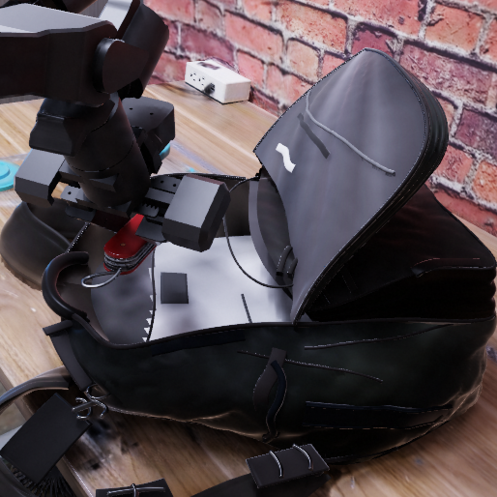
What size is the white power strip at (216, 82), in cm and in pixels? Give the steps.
Real size ≈ 15.8 cm
Endpoints: (185, 66), (248, 98)
Size in pixels = √((248 − 185)² + (98 − 66)²) = 71 px
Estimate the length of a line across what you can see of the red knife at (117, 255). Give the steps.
Real size ≈ 3.6 cm
Endpoints: (105, 243), (133, 271)
Size in pixels = √((133 − 105)² + (271 − 243)²) = 40 px
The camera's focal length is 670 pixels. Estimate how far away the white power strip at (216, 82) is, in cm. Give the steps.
Distance = focal length × real size / size in pixels = 670 × 15.8 / 71 = 149.1 cm
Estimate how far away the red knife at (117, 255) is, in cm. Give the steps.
Distance = focal length × real size / size in pixels = 670 × 3.6 / 40 = 60.3 cm
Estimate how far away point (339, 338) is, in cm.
61.5
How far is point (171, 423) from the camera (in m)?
0.646
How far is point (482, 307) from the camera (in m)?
0.630
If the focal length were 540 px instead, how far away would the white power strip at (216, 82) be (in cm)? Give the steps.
Distance = focal length × real size / size in pixels = 540 × 15.8 / 71 = 120.2 cm
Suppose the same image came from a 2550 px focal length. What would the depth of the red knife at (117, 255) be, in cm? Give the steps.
Distance = focal length × real size / size in pixels = 2550 × 3.6 / 40 = 229.5 cm
